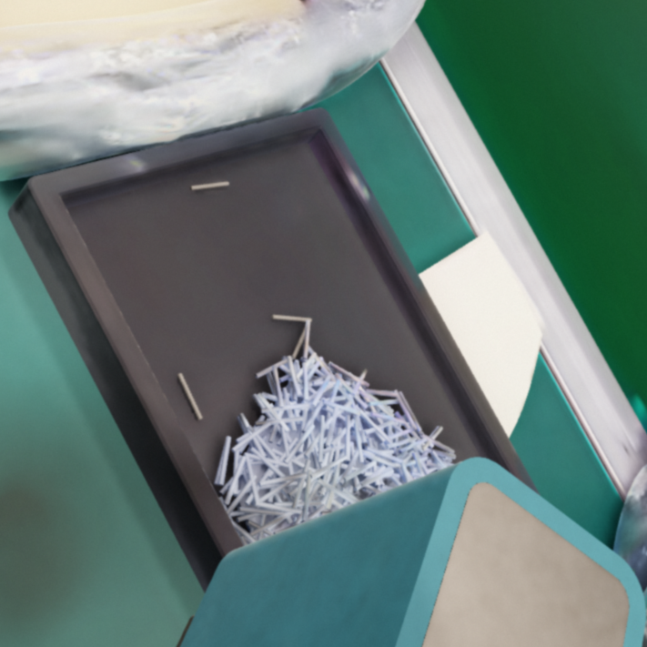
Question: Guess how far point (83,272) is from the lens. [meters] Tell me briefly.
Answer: Approximately 0.336 metres.

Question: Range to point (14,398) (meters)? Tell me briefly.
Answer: I'd say 0.331 metres.

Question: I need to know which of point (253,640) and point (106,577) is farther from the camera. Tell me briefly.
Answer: Point (106,577) is the more distant one.

